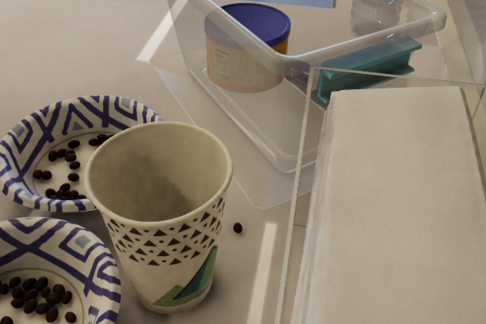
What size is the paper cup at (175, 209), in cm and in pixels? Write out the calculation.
Real size: about 12.1 cm
Edge pixels: (135, 126), (211, 283)
Size in the image = sqrt((211 - 135)^2 + (283 - 126)^2) = 174 px
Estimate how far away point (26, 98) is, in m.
0.54
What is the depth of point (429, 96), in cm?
27.8
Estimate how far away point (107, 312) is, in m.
0.30
